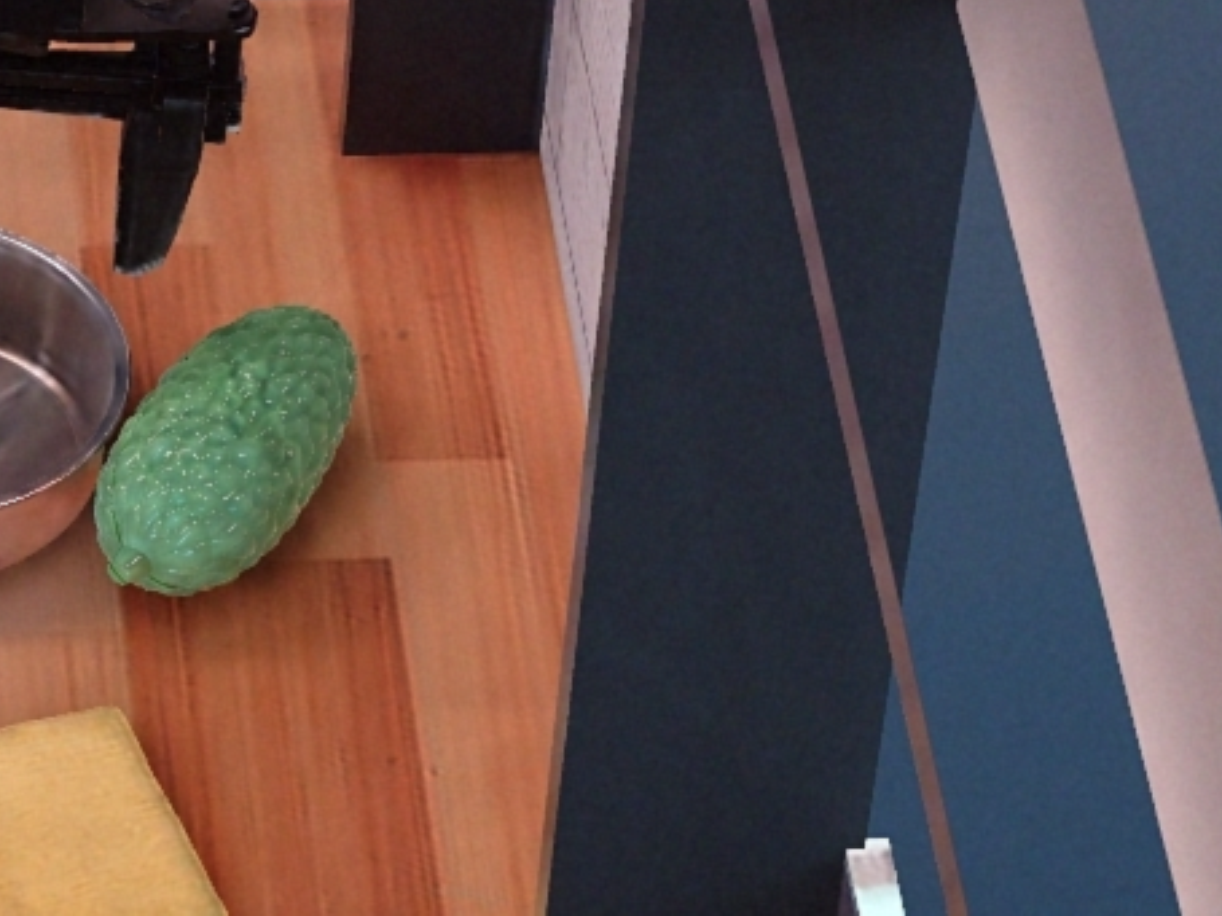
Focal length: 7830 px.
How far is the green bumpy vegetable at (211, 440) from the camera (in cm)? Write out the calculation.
True size ~ 4.2 cm
Opposite edges: (145, 396), (305, 503)
Apparent size = sqrt((305 - 145)**2 + (503 - 396)**2) = 192 px
Depth = focal length * true size / apparent size = 7830 * 4.2 / 192 = 171.3 cm
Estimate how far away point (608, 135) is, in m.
1.70
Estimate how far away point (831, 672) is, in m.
1.46
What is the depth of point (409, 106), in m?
1.79
